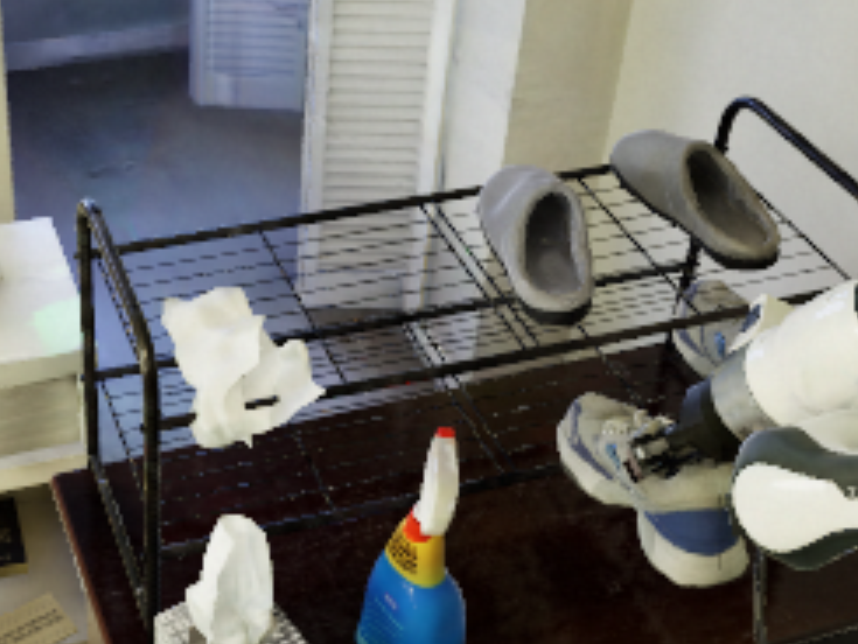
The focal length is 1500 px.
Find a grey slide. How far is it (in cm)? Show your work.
Position in the image: (544, 264)
Endpoints: (493, 256), (588, 233)
Apparent span = √((588 − 493)² + (256 − 233)²) = 98 px
Real span ≈ 10.2 cm
Depth = focal length × real span ÷ apparent span = 1500 × 10.2 ÷ 98 = 156.1 cm
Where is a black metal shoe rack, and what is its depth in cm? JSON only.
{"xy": [152, 610], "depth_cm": 154.7}
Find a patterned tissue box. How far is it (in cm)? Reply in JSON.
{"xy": [232, 614], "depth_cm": 144.8}
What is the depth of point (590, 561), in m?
1.71
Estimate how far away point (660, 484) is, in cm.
134.1
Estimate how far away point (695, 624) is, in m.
1.64
